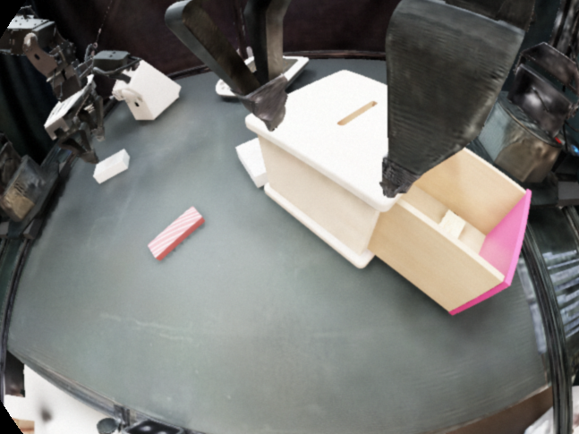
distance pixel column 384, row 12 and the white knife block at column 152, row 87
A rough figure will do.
57 cm.
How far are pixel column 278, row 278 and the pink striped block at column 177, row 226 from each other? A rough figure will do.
14 cm.
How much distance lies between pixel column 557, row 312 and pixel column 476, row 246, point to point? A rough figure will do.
15 cm.
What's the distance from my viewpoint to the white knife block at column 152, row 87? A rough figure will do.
41 cm.
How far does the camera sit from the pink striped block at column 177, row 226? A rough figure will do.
27 cm.
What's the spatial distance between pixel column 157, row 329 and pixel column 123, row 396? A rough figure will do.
9 cm.
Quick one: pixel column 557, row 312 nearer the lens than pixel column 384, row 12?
Yes.
